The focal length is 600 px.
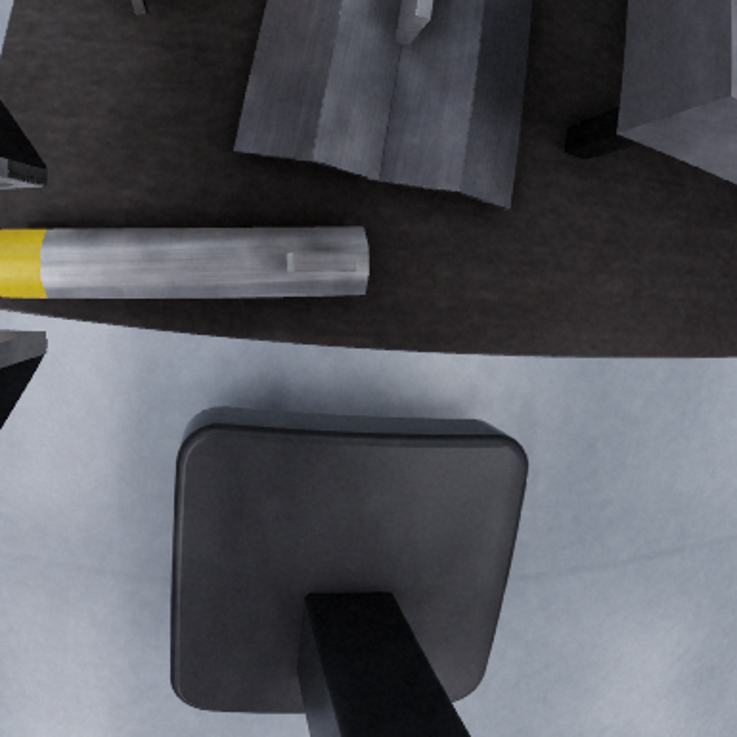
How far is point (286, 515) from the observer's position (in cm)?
91.9

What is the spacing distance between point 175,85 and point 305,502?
78.9 centimetres

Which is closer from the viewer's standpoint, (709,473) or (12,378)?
(12,378)

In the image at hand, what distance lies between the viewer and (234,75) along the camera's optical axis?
20.2 centimetres

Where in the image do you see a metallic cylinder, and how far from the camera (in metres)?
(142, 253), 0.185 metres

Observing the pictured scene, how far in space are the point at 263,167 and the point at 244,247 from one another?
4.0 cm

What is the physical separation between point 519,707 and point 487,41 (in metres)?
1.591

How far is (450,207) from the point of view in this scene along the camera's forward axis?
230 mm

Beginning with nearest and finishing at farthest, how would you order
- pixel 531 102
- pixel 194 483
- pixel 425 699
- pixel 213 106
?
pixel 213 106, pixel 531 102, pixel 425 699, pixel 194 483

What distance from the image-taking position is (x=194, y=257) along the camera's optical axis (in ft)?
0.619

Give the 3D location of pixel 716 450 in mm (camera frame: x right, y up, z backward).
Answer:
(888, -255, -1380)

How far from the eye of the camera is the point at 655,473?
1336 millimetres

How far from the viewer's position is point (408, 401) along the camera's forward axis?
3.789 feet

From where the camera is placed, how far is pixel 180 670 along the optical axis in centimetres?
93.3

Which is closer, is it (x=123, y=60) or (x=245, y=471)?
(x=123, y=60)

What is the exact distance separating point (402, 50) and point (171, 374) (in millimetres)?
923

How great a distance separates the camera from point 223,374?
42.02 inches

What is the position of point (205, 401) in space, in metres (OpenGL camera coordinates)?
(-0.292, -0.065, -1.069)
